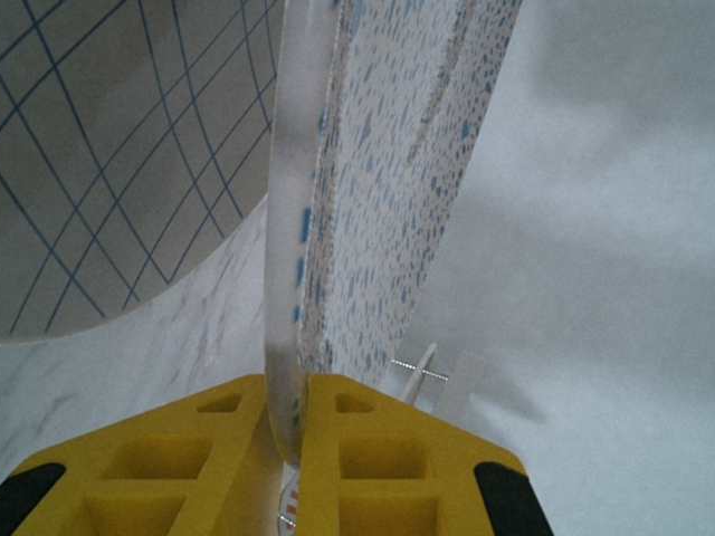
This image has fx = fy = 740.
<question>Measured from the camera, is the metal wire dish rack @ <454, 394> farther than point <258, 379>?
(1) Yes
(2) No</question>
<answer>1</answer>
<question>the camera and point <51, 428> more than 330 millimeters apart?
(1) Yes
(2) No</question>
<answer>2</answer>
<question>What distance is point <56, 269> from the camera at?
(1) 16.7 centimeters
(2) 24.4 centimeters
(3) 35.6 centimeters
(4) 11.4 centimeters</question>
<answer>1</answer>
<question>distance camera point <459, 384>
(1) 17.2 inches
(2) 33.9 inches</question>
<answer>1</answer>
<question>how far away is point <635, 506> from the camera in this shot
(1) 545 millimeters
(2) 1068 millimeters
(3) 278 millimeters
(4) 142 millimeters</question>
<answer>1</answer>
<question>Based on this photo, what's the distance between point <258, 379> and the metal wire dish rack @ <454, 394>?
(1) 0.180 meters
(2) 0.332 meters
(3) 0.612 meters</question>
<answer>2</answer>
